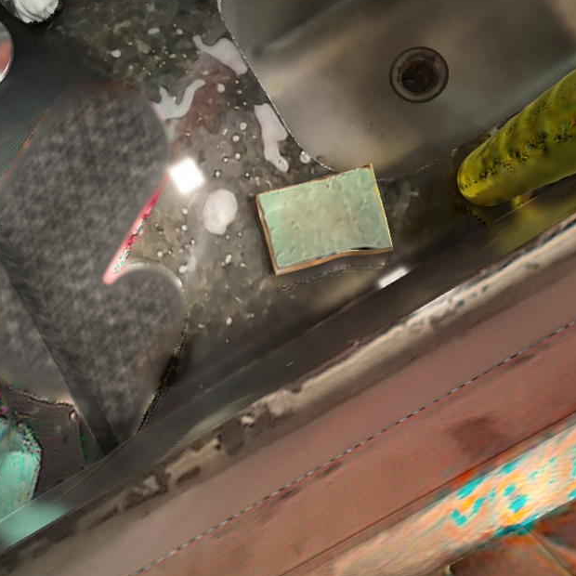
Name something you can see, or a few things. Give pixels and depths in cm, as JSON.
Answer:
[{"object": "yellow detergent bottle", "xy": [544, 141], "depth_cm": 15.5}]

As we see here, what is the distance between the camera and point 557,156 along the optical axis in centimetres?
15.6

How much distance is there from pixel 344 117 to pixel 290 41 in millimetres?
139

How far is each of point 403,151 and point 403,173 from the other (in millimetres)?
35

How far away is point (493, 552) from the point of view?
68 mm

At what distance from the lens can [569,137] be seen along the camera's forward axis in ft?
0.475

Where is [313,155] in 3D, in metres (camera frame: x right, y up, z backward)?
(0.038, 0.200, -0.391)

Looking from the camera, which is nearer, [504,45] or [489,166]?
[489,166]

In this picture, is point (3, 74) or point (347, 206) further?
point (3, 74)

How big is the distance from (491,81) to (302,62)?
0.927ft

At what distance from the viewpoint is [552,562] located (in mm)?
61

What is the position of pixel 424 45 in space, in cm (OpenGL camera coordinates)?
(20.7, 36.9, -39.3)

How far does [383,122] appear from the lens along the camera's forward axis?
15.44 inches

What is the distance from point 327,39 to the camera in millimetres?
391

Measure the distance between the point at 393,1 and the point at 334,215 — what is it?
420 millimetres

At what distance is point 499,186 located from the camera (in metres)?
0.201

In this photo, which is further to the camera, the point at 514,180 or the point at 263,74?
the point at 263,74

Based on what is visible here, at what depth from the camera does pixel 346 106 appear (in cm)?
39.4
